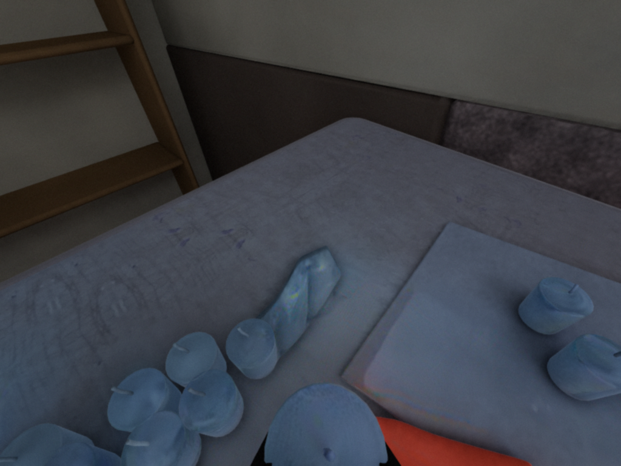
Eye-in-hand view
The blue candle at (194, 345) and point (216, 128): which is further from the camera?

Point (216, 128)

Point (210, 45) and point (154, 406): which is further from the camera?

Point (210, 45)

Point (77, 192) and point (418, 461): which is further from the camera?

Point (77, 192)

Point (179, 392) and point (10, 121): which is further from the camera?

Point (10, 121)

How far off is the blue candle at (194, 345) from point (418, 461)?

173mm

